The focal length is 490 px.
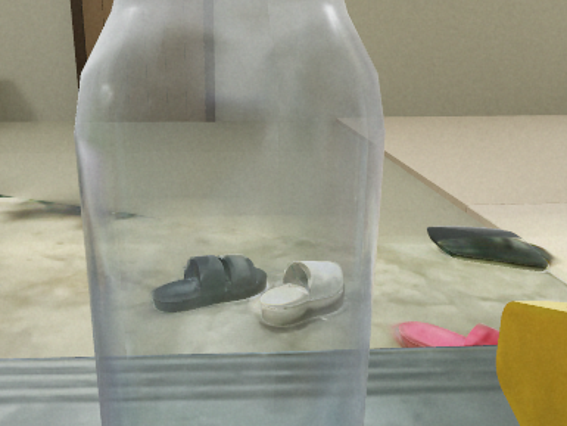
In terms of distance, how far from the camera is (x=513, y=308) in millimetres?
81

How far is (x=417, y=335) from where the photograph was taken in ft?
3.133

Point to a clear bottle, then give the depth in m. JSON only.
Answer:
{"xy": [209, 302], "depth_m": 0.057}

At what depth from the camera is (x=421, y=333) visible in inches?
37.82

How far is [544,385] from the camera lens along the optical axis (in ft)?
0.244

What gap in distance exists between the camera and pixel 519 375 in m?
0.080

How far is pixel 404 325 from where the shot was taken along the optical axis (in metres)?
0.985
